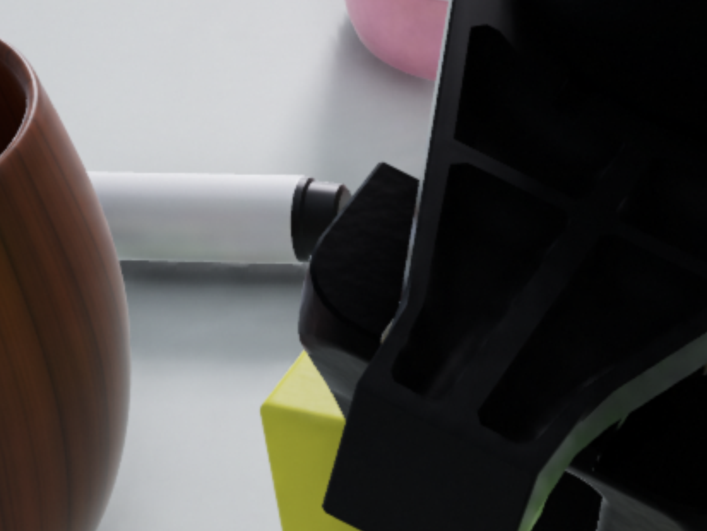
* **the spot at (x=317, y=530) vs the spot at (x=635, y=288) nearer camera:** The spot at (x=635, y=288)
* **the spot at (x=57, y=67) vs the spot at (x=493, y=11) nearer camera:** The spot at (x=493, y=11)
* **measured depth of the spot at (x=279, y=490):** 45 cm
